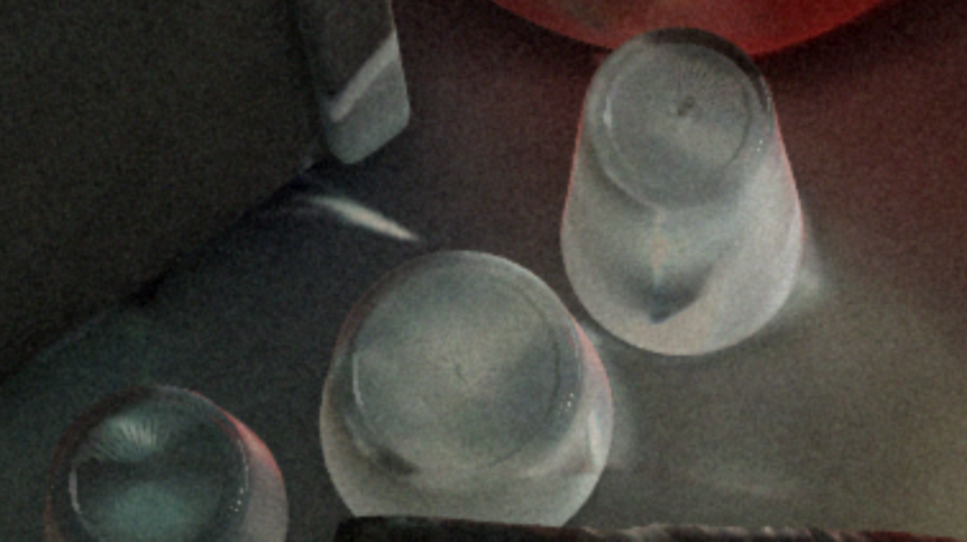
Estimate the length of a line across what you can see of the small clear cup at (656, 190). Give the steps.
Real span ≈ 4.4 cm
Opposite edges: (567, 190), (795, 190)
Span in the image = 795 − 567 = 228 px
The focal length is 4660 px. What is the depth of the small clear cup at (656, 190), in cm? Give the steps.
Depth = focal length × real span ÷ span in the image = 4660 × 4.4 ÷ 228 = 89.9 cm
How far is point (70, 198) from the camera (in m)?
0.856
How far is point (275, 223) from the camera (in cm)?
93.7
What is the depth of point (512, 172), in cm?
94.1
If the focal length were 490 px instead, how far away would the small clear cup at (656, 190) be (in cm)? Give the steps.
Depth = focal length × real span ÷ span in the image = 490 × 4.4 ÷ 228 = 9.5 cm
